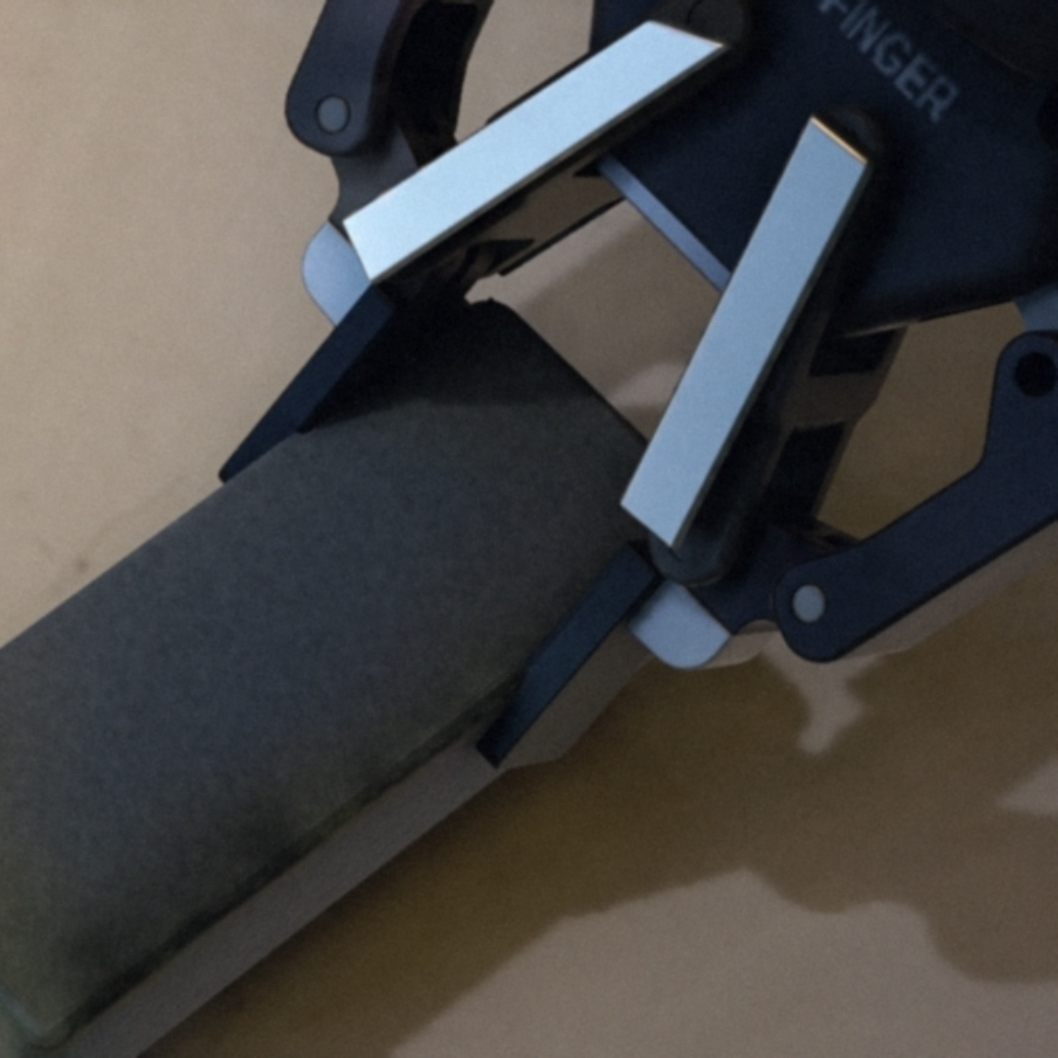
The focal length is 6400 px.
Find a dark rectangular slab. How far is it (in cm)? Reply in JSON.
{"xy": [354, 556], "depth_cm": 87.4}
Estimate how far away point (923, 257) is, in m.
0.836
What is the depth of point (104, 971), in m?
0.841
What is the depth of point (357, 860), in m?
0.873
